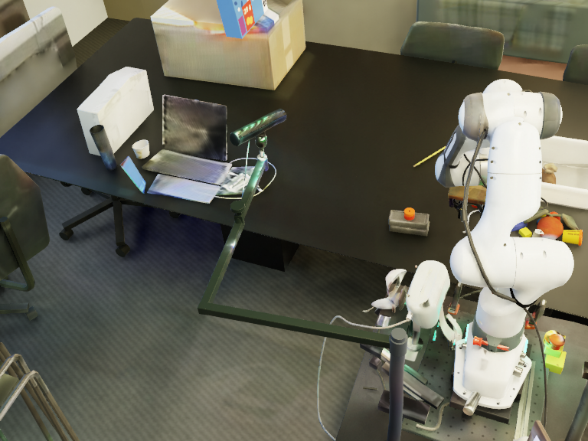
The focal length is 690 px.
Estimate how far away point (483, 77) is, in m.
2.900
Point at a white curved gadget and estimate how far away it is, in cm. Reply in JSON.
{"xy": [397, 274], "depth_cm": 181.8}
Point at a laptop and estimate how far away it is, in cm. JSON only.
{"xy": [191, 137], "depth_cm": 263.9}
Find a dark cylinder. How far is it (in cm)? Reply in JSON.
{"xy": [96, 132], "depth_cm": 255.2}
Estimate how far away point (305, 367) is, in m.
2.793
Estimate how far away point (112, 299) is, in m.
3.138
